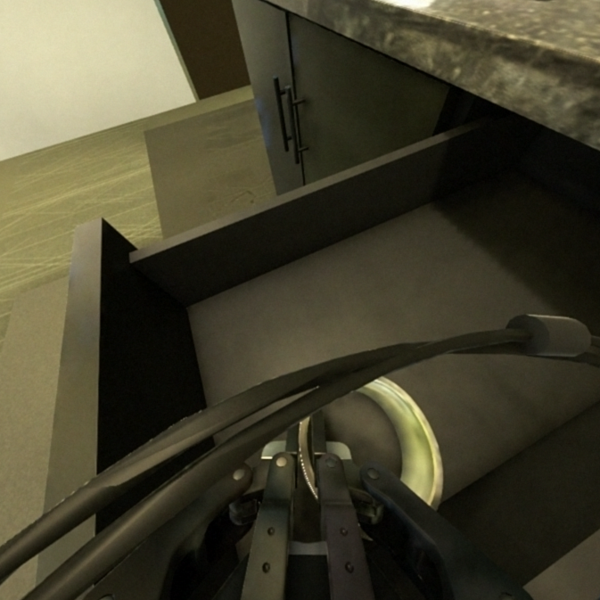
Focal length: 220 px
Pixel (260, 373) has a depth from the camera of 216 millimetres.
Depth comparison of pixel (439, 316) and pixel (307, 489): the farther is pixel (439, 316).
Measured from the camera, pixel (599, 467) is 116 millimetres away.
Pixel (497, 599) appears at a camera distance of 64 millimetres.
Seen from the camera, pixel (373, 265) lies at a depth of 257 millimetres.
